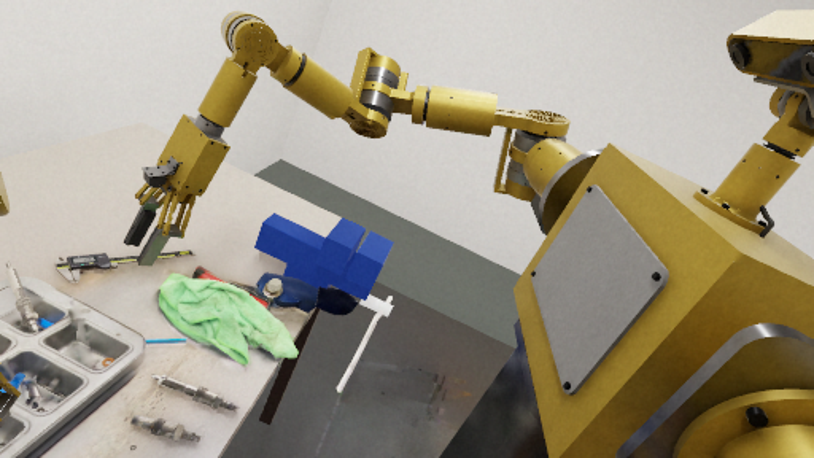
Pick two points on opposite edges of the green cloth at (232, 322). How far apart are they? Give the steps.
True size ≈ 26.7 cm
Edge pixels: (161, 286), (297, 356)
Size in the image = sqrt((297 - 161)^2 + (356 - 286)^2) = 153 px
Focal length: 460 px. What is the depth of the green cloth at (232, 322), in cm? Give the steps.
Distance = focal length * true size / size in the image = 460 * 26.7 / 153 = 80.3 cm
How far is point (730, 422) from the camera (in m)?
0.282
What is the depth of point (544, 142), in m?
0.829
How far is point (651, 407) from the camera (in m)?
0.385
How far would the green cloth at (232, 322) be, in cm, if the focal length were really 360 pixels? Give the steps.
Distance = focal length * true size / size in the image = 360 * 26.7 / 153 = 62.8 cm
